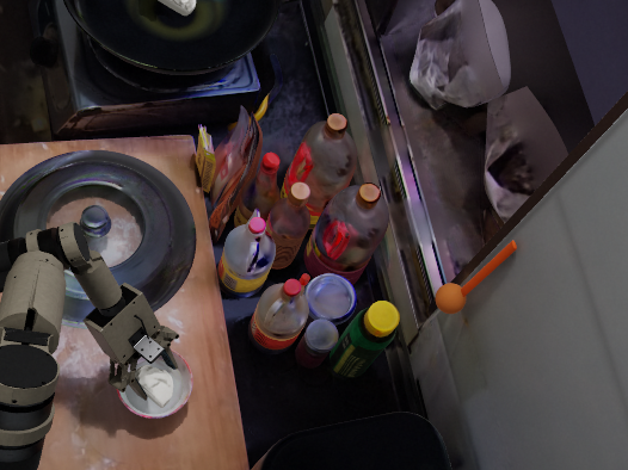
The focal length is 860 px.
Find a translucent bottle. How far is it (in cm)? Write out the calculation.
Position in the image: (250, 271)
Endpoints: (224, 245), (273, 262)
Apparent size = √((273 - 224)² + (262 - 245)²) = 52 px
Physical size ≈ 8.4 cm
Distance = focal length × physical size / apparent size = 860 × 8.4 / 52 = 138.9 cm
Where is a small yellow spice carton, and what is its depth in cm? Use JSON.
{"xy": [204, 154], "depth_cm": 148.8}
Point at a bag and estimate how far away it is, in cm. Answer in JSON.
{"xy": [467, 35], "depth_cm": 152.1}
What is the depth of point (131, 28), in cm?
150.6
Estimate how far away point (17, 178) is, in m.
1.486
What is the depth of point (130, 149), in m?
1.561
